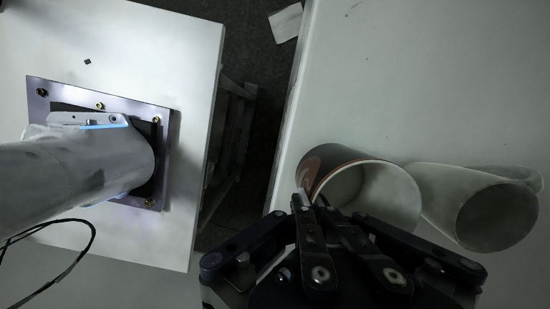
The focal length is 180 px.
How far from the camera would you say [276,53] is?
1.03 m

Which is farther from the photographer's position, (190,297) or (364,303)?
(190,297)

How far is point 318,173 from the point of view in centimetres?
14.9

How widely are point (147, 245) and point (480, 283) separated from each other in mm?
596

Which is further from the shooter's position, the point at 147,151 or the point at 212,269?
the point at 147,151

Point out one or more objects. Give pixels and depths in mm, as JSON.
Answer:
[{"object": "square sheet", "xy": [282, 28], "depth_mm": 995}, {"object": "white mug", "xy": [501, 217], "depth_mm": 171}]

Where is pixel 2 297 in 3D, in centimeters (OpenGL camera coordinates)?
(-135.5, -71.0, -87.8)

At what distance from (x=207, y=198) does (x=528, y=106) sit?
1.35 m

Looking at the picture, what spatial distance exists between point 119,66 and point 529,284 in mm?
847

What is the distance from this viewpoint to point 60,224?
0.45 meters

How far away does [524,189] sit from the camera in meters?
0.15

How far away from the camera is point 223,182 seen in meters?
1.22

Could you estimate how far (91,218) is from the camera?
44.6 cm

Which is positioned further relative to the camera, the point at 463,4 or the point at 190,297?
the point at 190,297

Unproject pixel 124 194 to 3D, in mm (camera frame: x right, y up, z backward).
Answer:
(-327, -86, -383)

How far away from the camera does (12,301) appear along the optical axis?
0.87 metres

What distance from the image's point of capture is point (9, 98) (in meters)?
0.39

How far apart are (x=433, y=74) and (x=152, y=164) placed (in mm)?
496
